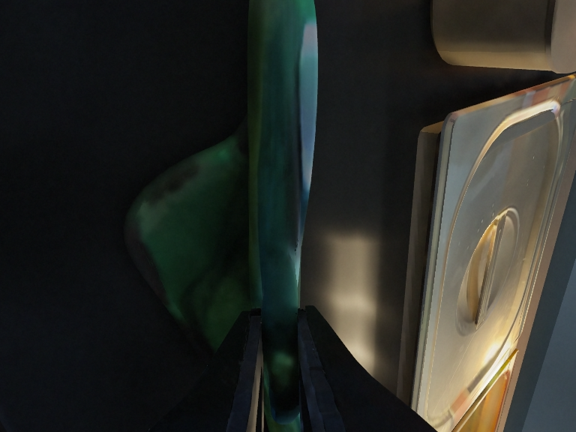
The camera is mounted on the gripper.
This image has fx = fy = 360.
Prompt: Relative to my fingertips, how far to the side is the steel tray lid at (498, 271), in cm?
Response: right by 23.5 centimeters

Prompt: How far must the jaws travel forward to reach the level of the steel tray lid at (498, 271), in cm?
Response: ~22.6 centimeters

